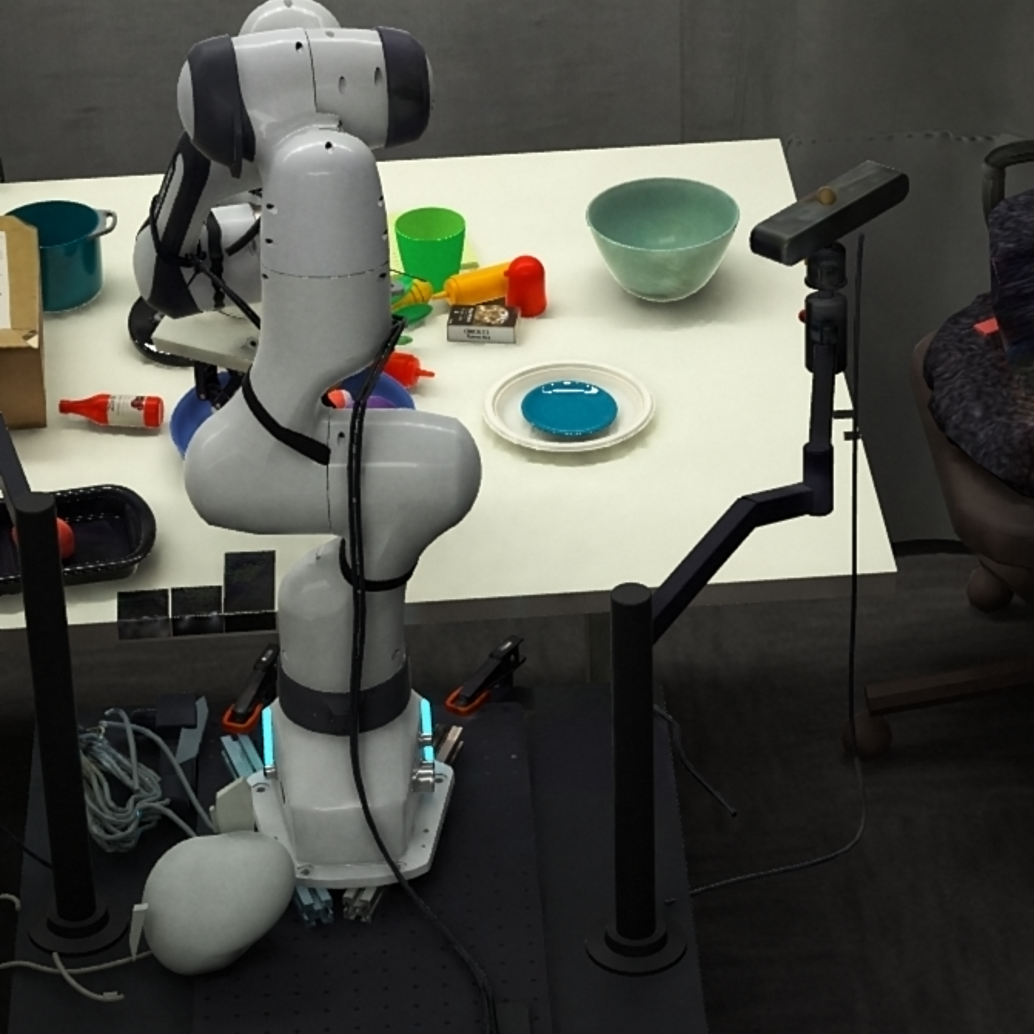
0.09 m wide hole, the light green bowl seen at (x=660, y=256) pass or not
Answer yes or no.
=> no
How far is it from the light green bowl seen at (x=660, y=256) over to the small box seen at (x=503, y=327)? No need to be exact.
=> The light green bowl seen at (x=660, y=256) and the small box seen at (x=503, y=327) are 0.2 m apart.
